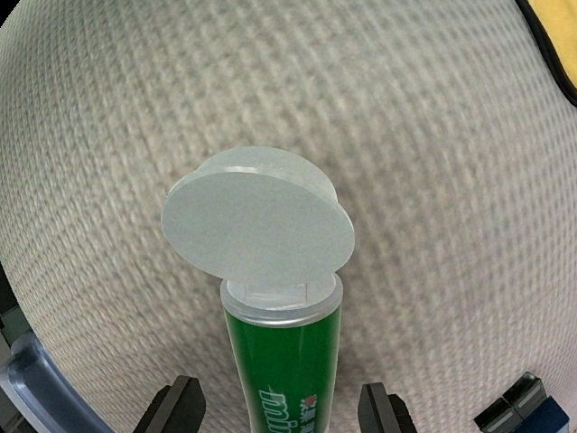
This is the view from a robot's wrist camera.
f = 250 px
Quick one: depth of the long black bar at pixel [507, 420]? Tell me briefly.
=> It's about 94 millimetres away.
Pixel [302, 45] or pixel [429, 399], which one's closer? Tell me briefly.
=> Pixel [302, 45] is in front.
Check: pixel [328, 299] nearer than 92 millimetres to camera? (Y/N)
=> Y.
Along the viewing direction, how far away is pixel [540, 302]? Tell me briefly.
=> Depth: 93 millimetres.
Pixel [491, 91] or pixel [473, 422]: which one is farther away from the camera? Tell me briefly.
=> Looks like pixel [473, 422].
